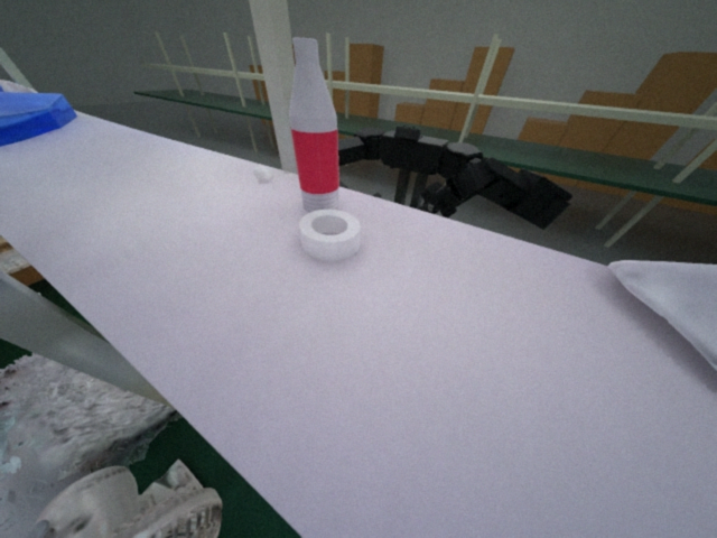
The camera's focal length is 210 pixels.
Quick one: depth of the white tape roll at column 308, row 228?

about 276 millimeters

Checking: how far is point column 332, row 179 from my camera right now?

about 329 millimeters

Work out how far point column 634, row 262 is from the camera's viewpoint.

about 261 millimeters

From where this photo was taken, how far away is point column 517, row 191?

about 548 millimeters

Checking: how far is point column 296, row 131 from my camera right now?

about 281 millimeters

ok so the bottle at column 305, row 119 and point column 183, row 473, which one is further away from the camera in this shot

point column 183, row 473

